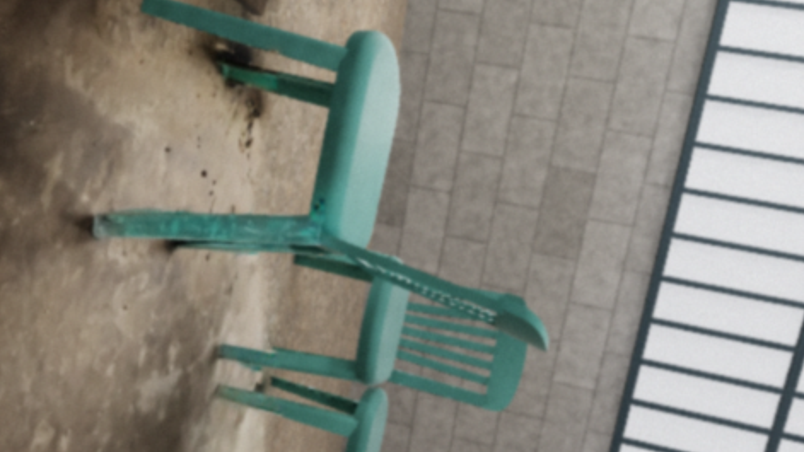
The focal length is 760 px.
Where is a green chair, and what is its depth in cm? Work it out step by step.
Position in the image: (357, 193)
Opposite edges: (324, 253), (382, 34)
Apparent size = √((382 − 324)² + (253 − 34)²) = 227 px
Physical size ≈ 39.2 cm
Depth = focal length × physical size / apparent size = 760 × 39.2 / 227 = 131.2 cm
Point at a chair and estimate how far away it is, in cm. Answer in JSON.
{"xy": [379, 321], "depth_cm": 189.7}
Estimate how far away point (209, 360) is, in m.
1.936
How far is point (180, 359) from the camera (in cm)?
177.0
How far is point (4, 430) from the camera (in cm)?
115.2
